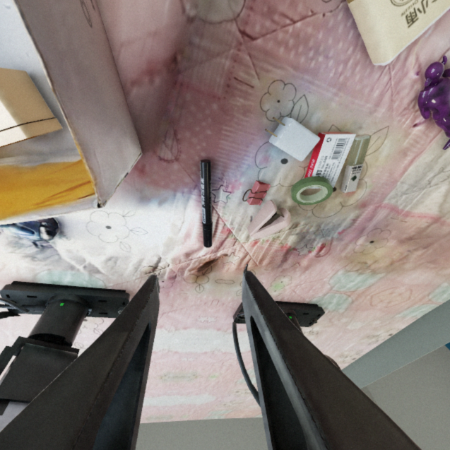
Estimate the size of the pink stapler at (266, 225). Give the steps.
Physical size: about 5.7 cm
Edges: (258, 238), (281, 207)
Size in pixels = sqrt((281 - 258)^2 + (238 - 207)^2) = 39 px
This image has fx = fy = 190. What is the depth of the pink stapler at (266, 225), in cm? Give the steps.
Depth = focal length * physical size / size in pixels = 190 * 5.7 / 39 = 27.8 cm
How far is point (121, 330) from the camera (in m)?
0.060
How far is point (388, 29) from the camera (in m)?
0.157
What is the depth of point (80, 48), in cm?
10.6
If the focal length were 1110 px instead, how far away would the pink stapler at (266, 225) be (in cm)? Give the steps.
Depth = focal length * physical size / size in pixels = 1110 * 5.7 / 39 = 162.2 cm
